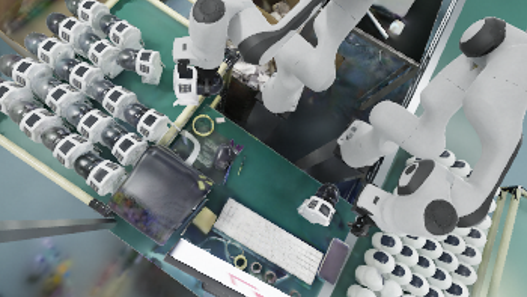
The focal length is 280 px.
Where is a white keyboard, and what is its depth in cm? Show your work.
Pixel: (274, 237)
Endpoints: (221, 212), (317, 270)
Span in pixels = √((317 - 221)² + (270 - 212)²) = 112 px
True span ≈ 42.2 cm
Depth = focal length · true span / span in pixels = 280 · 42.2 / 112 = 105.5 cm
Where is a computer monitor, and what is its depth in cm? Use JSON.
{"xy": [238, 296], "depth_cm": 63.9}
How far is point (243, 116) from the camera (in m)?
1.925
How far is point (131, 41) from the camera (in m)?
1.087
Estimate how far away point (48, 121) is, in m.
0.903
